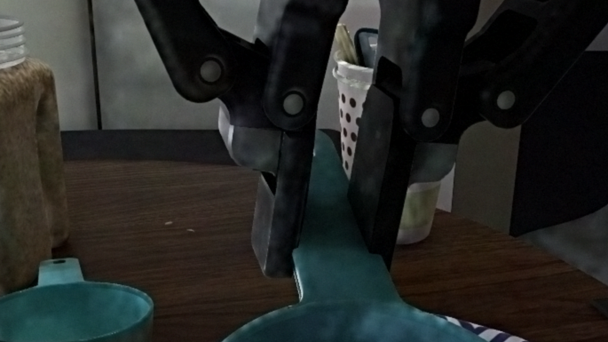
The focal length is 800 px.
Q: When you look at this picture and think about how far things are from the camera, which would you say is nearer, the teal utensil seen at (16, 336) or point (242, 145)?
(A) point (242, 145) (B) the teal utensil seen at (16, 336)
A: A
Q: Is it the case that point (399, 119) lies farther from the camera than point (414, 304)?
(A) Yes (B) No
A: B
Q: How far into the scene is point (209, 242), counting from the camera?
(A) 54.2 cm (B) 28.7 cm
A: A
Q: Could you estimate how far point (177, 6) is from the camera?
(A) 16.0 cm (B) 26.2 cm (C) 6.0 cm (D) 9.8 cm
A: A
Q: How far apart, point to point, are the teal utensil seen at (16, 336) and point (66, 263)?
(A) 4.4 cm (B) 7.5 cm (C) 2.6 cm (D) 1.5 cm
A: B
